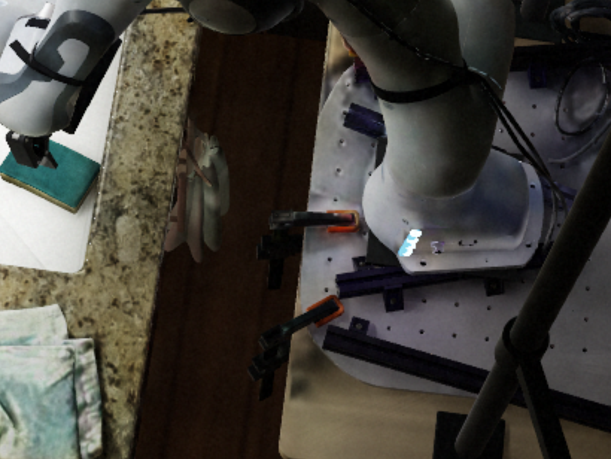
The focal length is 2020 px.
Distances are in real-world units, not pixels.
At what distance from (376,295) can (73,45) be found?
56.0cm

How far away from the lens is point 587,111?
8.476ft

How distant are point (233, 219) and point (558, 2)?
37.16 inches

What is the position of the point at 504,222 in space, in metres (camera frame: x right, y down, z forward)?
(0.239, -0.008, 2.413)

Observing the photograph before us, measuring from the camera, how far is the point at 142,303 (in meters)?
2.44

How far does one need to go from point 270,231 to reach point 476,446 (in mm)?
1124

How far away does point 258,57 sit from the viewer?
3540mm

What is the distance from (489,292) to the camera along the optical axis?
2.48 m

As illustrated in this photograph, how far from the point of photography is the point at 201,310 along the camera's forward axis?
11.011 ft

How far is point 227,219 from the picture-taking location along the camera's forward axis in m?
3.42

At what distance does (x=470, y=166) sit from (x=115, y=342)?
1.767 ft

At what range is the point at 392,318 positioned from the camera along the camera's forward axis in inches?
97.03

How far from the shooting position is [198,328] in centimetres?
334.4

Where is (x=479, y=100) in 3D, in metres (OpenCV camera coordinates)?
(0.183, -0.136, 2.121)

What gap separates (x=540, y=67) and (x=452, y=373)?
0.43 metres

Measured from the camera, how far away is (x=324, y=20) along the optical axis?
3.37 meters

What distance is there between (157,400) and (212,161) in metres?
0.60

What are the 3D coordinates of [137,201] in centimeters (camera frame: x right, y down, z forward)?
(-20.6, -3.4, 248.7)
